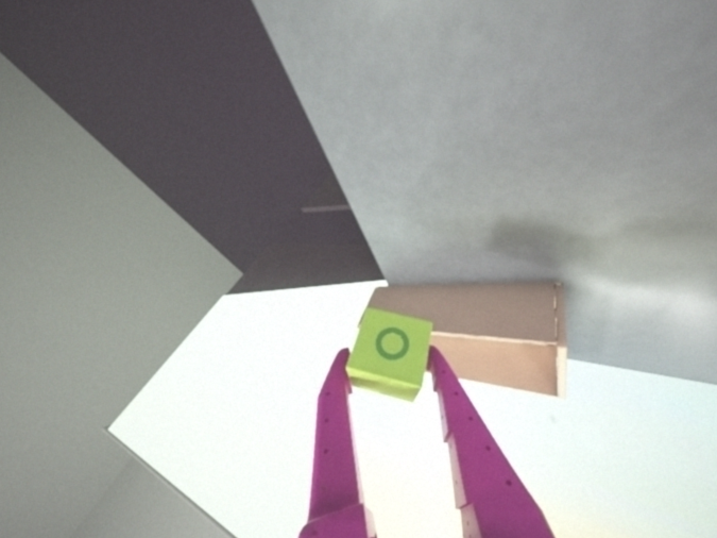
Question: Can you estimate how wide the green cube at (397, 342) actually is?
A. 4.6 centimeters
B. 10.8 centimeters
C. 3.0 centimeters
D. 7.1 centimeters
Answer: C. 3.0 centimeters

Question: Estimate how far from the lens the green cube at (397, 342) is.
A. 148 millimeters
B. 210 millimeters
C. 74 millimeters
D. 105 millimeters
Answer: D. 105 millimeters

